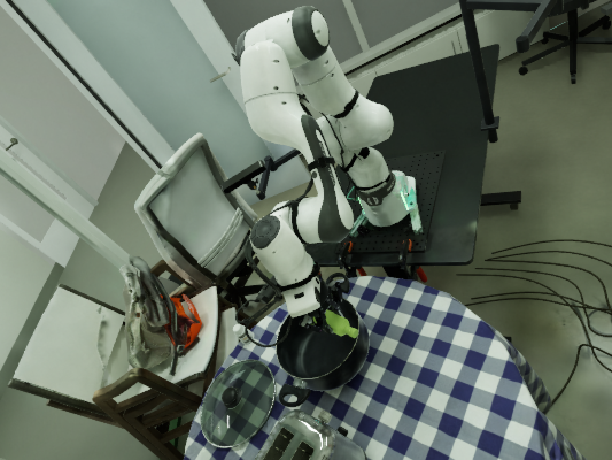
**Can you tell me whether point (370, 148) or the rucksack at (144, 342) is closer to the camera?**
point (370, 148)

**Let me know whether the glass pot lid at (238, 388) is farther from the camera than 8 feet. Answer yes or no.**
no

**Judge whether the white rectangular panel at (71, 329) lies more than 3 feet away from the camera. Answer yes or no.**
yes

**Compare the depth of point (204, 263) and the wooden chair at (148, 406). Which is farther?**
point (204, 263)

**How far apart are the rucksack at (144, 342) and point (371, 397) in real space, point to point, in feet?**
3.3 feet

